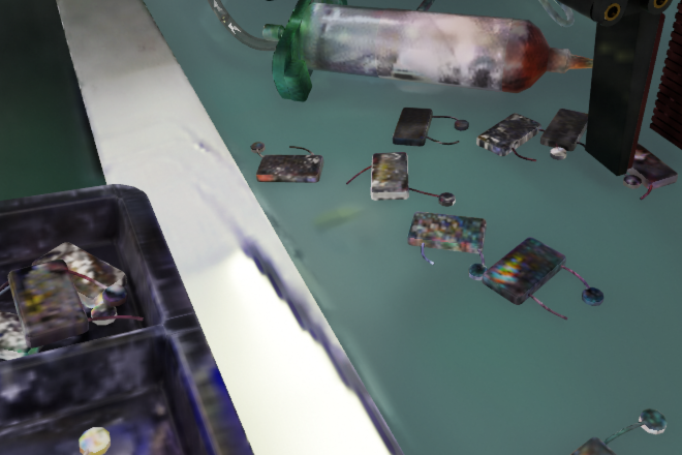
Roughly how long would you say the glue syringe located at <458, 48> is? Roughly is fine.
5 inches

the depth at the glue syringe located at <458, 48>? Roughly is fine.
13 inches

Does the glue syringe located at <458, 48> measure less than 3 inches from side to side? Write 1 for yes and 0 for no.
1

